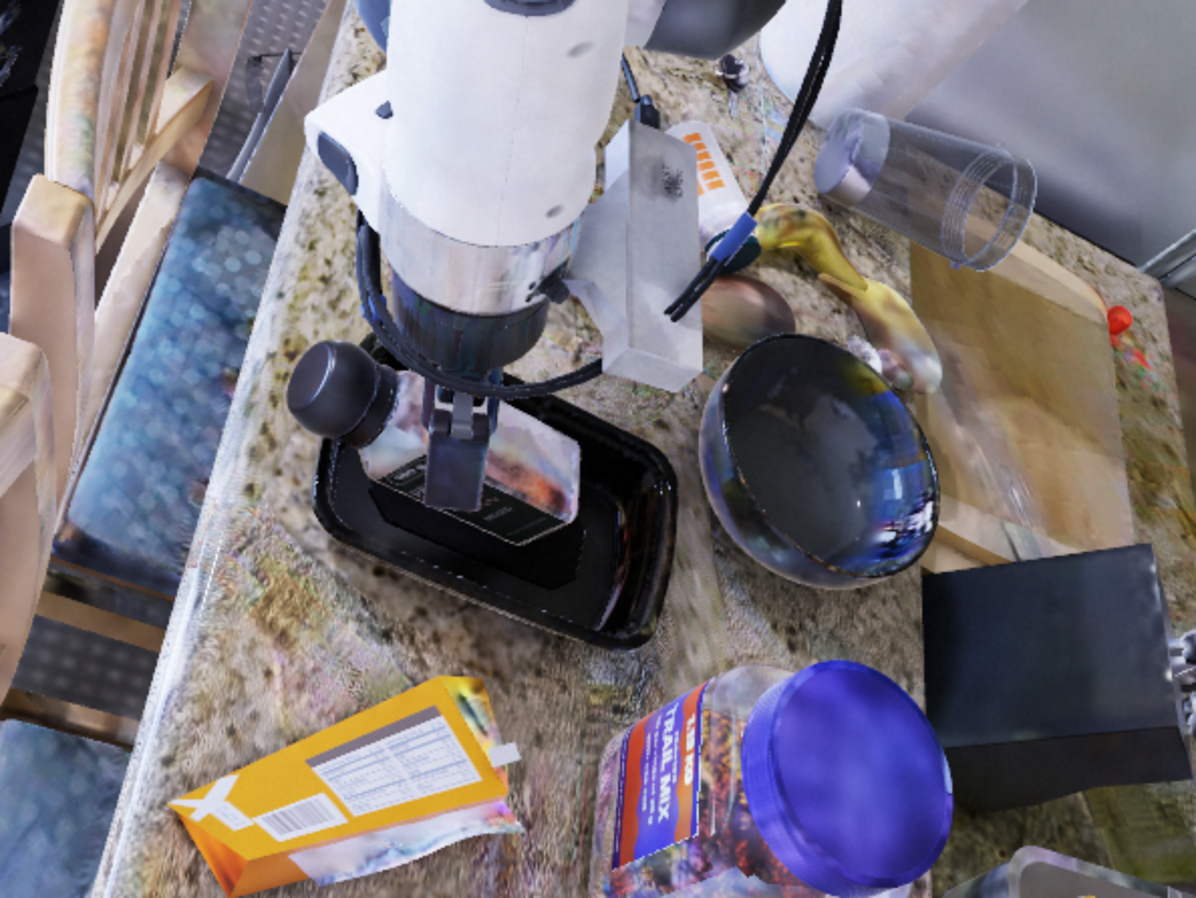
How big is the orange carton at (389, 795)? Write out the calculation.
Physical size ≈ 15.2 cm
Edge pixels: (215, 877), (502, 743)
Size in the image = √((502 - 215)² + (877 - 743)²) = 317 px
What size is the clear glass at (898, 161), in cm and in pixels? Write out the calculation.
Physical size ≈ 17.9 cm
Edge pixels: (831, 124), (1024, 231)
Size in the image = √((1024 - 831)² + (231 - 124)²) = 221 px
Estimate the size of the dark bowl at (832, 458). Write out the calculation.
Physical size ≈ 18.0 cm
Edge pixels: (734, 358), (896, 573)
Size in the image = √((896 - 734)² + (573 - 358)²) = 269 px
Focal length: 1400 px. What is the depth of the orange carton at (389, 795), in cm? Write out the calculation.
Depth = focal length × physical size / size in the image = 1400 × 15.2 / 317 = 67.1 cm
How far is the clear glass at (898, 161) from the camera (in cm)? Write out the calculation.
Depth = focal length × physical size / size in the image = 1400 × 17.9 / 221 = 113.4 cm
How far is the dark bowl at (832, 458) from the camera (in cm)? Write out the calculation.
Depth = focal length × physical size / size in the image = 1400 × 18.0 / 269 = 93.7 cm
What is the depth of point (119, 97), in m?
0.948
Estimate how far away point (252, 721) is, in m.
0.714
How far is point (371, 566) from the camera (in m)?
0.788
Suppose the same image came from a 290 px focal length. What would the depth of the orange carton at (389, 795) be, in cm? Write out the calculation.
Depth = focal length × physical size / size in the image = 290 × 15.2 / 317 = 13.9 cm
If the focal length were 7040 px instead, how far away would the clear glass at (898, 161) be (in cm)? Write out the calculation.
Depth = focal length × physical size / size in the image = 7040 × 17.9 / 221 = 570.2 cm
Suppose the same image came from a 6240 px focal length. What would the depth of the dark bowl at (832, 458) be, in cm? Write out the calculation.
Depth = focal length × physical size / size in the image = 6240 × 18.0 / 269 = 417.5 cm
